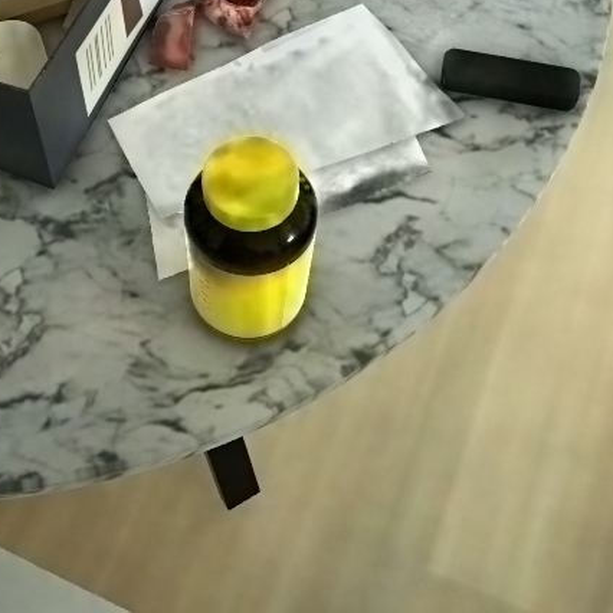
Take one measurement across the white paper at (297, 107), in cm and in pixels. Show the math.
True size ≈ 23.5 cm
Edges: (135, 174), (412, 60)
Size in the image = √((412 - 135)² + (174 - 60)²) = 300 px
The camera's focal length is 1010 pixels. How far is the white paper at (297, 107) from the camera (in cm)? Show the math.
Distance = focal length × true size / size in the image = 1010 × 23.5 / 300 = 79.1 cm
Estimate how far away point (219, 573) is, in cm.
131.4
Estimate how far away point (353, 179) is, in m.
0.741
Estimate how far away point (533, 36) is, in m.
0.811
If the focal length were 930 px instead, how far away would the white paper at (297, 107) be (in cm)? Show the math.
Distance = focal length × true size / size in the image = 930 × 23.5 / 300 = 72.8 cm
